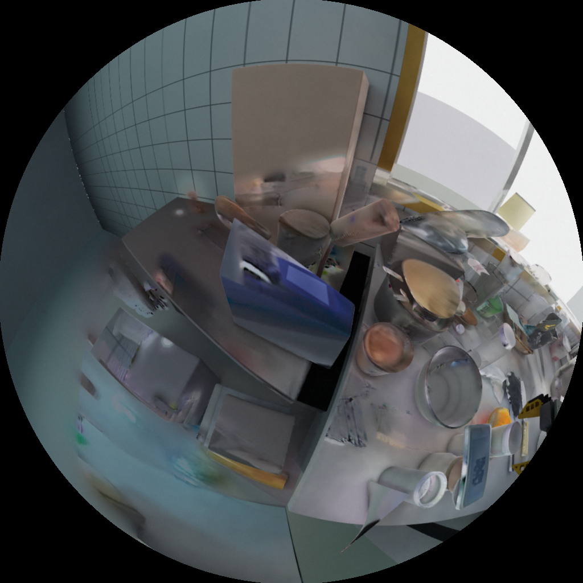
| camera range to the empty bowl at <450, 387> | 14.0 inches. |
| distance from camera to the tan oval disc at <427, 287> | 14.2 inches. |
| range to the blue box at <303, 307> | 12.6 inches. |
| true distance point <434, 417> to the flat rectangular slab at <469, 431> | 3.3 inches. |
